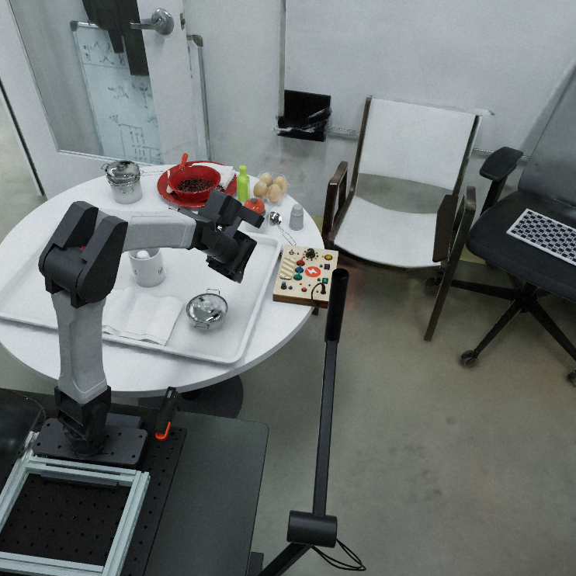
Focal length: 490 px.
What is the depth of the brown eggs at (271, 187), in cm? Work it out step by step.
Real span ~ 10.6 cm
Edges: (253, 181), (286, 192)
Apparent span = sqrt((286 - 253)**2 + (192 - 181)**2) = 35 px
Distance = focal length * real span / apparent span = 490 * 10.6 / 35 = 148.4 cm
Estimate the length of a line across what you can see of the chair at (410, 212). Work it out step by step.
Real span ~ 53.8 cm
Edges: (328, 184), (468, 232)
Apparent span = sqrt((468 - 328)**2 + (232 - 184)**2) = 148 px
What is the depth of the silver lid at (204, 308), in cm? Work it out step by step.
Real span ~ 9.1 cm
Edges: (187, 308), (226, 308)
Apparent span = 226 - 187 = 39 px
Distance = focal length * real span / apparent span = 490 * 9.1 / 39 = 114.3 cm
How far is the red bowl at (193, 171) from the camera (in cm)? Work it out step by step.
Real span ~ 15.6 cm
Edges: (167, 183), (218, 183)
Apparent span = 218 - 167 = 51 px
Distance = focal length * real span / apparent span = 490 * 15.6 / 51 = 149.9 cm
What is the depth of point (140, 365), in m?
1.109
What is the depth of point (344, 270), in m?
0.685
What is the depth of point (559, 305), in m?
2.292
